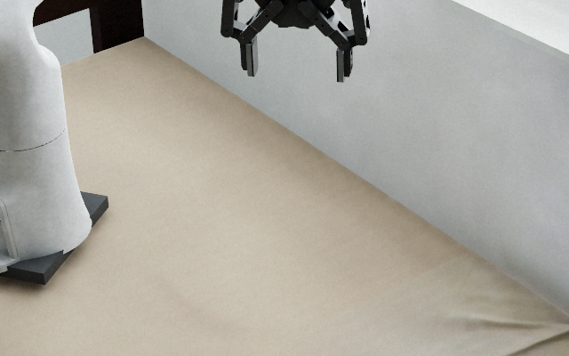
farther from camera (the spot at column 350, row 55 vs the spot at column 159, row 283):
The spot at column 159, row 283
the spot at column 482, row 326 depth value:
1.69 meters
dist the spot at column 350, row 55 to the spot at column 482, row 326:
0.36 meters
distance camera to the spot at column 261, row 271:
1.78 meters
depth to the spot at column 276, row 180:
1.94 meters
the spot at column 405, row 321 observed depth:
1.70 meters
